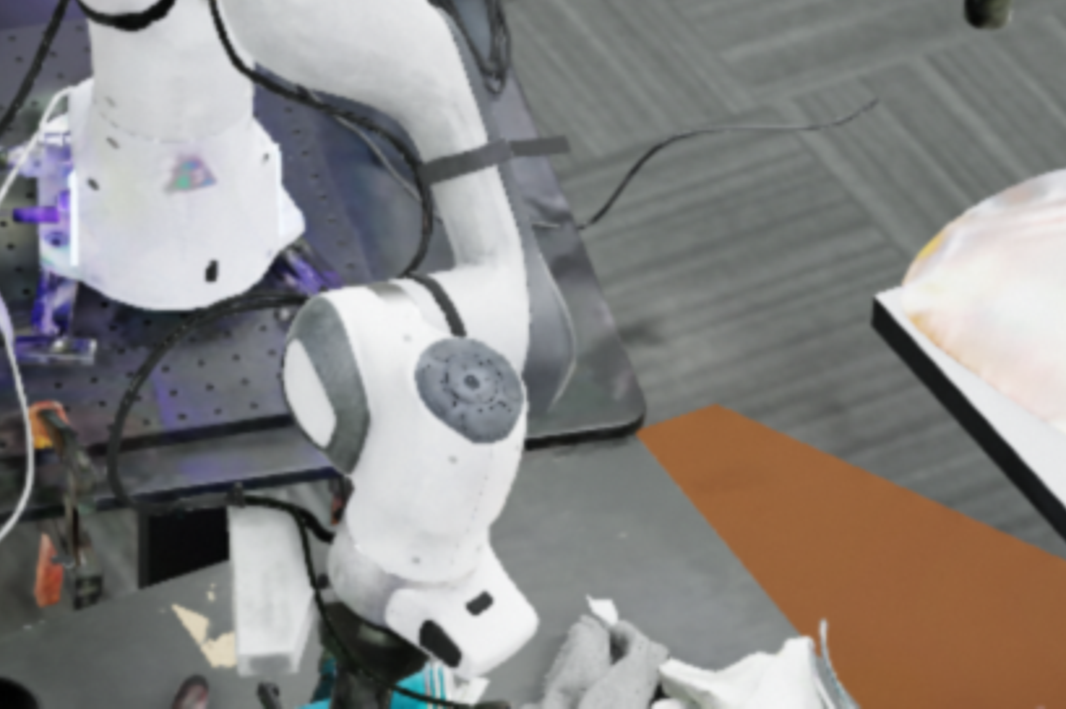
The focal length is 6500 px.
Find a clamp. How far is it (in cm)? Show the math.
Pixel: (48, 593)
Endpoints: (63, 412), (69, 599)
Span in the image = sqrt((69 - 63)^2 + (599 - 412)^2) = 187 px
Actual span: about 13.0 cm
Depth = focal length * actual span / span in the image = 6500 * 13.0 / 187 = 451.9 cm
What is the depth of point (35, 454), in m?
4.45
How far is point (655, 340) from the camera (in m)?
5.71
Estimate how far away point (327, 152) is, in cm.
471.7
